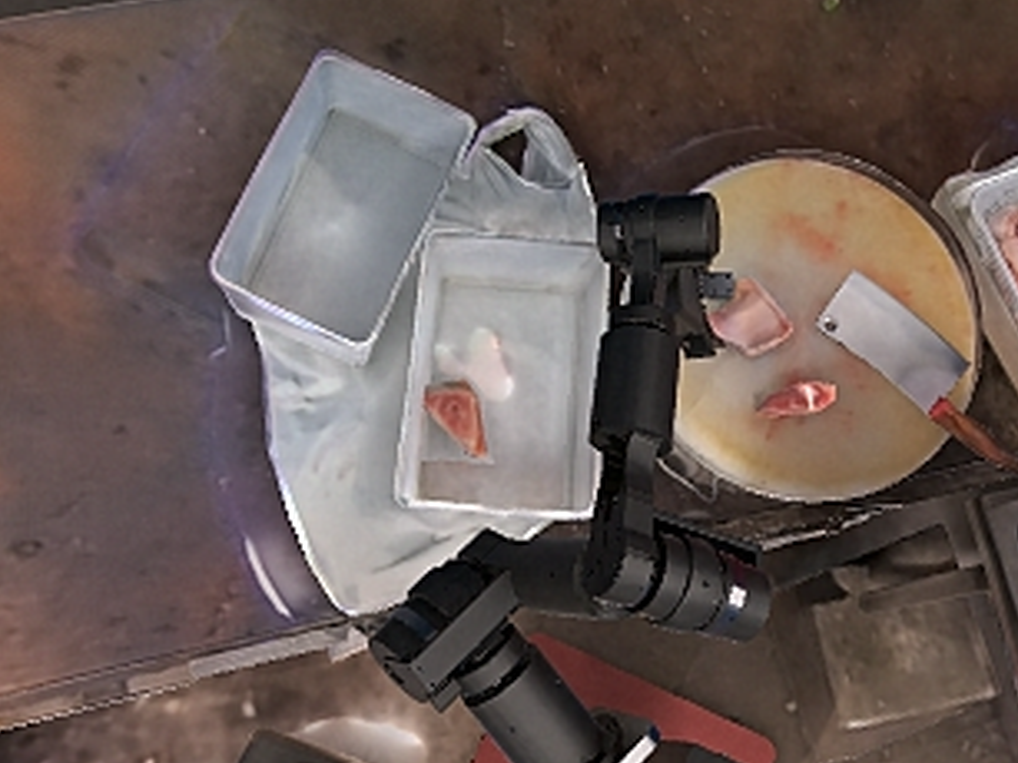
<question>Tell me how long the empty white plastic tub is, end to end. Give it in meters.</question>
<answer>0.34 m.</answer>
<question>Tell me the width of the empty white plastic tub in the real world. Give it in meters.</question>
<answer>0.21 m.</answer>
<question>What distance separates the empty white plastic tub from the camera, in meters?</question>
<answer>1.80 m.</answer>
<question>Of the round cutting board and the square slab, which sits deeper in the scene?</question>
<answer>The square slab.</answer>
